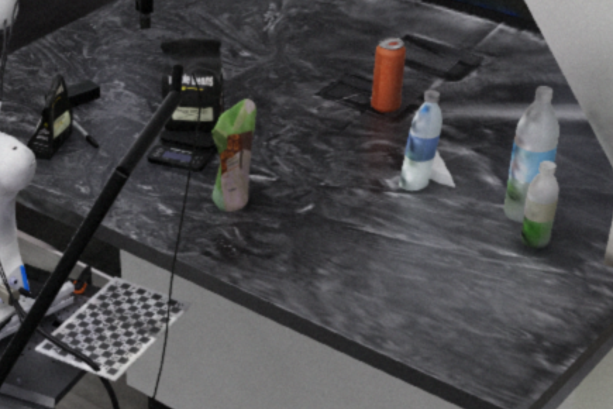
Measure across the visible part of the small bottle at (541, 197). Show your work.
Physical size ≈ 17.4 cm
Opposite edges: (532, 247), (549, 161)
Apparent size = sqrt((549 - 532)^2 + (247 - 161)^2) = 88 px
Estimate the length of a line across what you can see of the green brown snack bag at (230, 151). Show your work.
Physical size ≈ 21.5 cm
Opposite edges: (225, 211), (235, 104)
Apparent size = sqrt((235 - 225)^2 + (211 - 104)^2) = 107 px
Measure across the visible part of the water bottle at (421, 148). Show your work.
Physical size ≈ 19.0 cm
Opposite edges: (412, 190), (431, 103)
Apparent size = sqrt((431 - 412)^2 + (190 - 103)^2) = 89 px
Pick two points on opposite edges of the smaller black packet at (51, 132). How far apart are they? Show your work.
Physical size ≈ 16.7 cm
Opposite edges: (42, 159), (67, 90)
Apparent size = sqrt((67 - 42)^2 + (159 - 90)^2) = 73 px
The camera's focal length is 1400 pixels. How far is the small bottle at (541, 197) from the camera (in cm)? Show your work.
Distance from the camera = focal length * physical size / apparent size = 1400 * 17.4 / 88 = 276.8 cm
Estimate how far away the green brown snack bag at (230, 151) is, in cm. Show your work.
Distance from the camera = focal length * physical size / apparent size = 1400 * 21.5 / 107 = 281.3 cm
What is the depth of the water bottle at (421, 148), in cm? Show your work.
Distance from the camera = focal length * physical size / apparent size = 1400 * 19.0 / 89 = 298.9 cm
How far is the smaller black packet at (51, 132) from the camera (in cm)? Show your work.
Distance from the camera = focal length * physical size / apparent size = 1400 * 16.7 / 73 = 320.3 cm
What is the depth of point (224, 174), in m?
2.791
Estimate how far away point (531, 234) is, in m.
2.687
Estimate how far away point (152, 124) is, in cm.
231.4
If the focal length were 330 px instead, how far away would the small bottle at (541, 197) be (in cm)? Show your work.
Distance from the camera = focal length * physical size / apparent size = 330 * 17.4 / 88 = 65.2 cm
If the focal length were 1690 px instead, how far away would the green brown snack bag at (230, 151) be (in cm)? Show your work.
Distance from the camera = focal length * physical size / apparent size = 1690 * 21.5 / 107 = 339.6 cm
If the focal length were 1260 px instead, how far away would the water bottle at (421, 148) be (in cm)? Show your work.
Distance from the camera = focal length * physical size / apparent size = 1260 * 19.0 / 89 = 269.0 cm
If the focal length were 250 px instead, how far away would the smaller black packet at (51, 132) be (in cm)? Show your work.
Distance from the camera = focal length * physical size / apparent size = 250 * 16.7 / 73 = 57.2 cm
